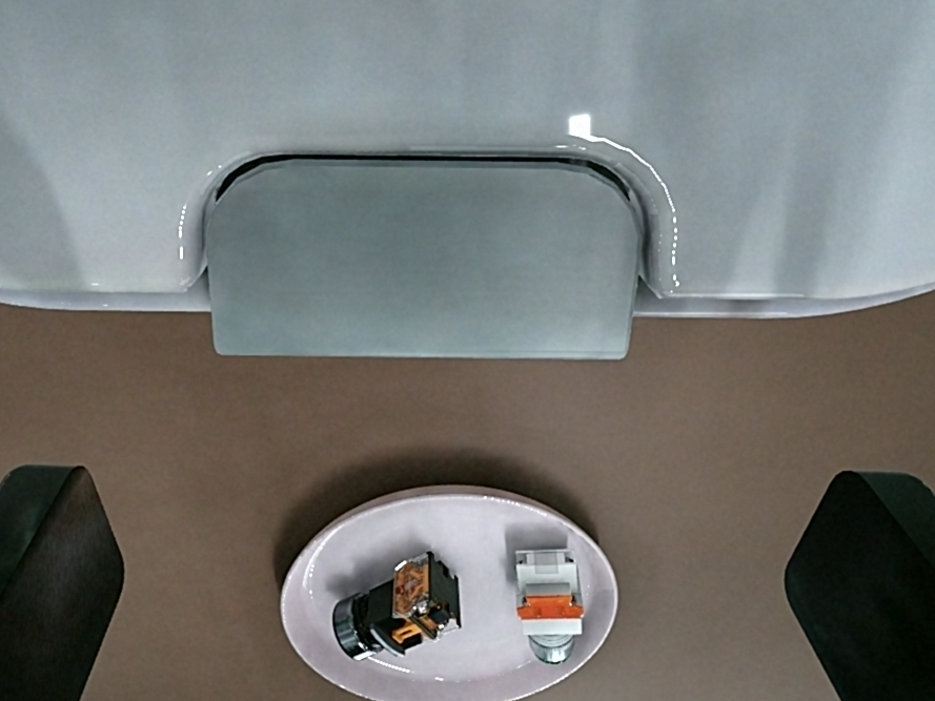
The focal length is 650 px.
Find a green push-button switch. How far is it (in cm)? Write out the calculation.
Position in the image: (547, 578)
Edges: (516, 608), (582, 605)
Span in the image = sqrt((582 - 516)^2 + (608 - 605)^2) = 66 px
Actual span: about 3.4 cm
Depth = focal length * actual span / span in the image = 650 * 3.4 / 66 = 33.5 cm
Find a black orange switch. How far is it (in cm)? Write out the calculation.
Position in the image: (424, 611)
Edges: (339, 645), (458, 579)
Span in the image = sqrt((458 - 339)^2 + (645 - 579)^2) = 136 px
Actual span: about 7.4 cm
Depth = focal length * actual span / span in the image = 650 * 7.4 / 136 = 35.4 cm
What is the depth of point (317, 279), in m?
0.094
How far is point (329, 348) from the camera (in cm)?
10.1
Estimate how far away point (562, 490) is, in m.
0.335
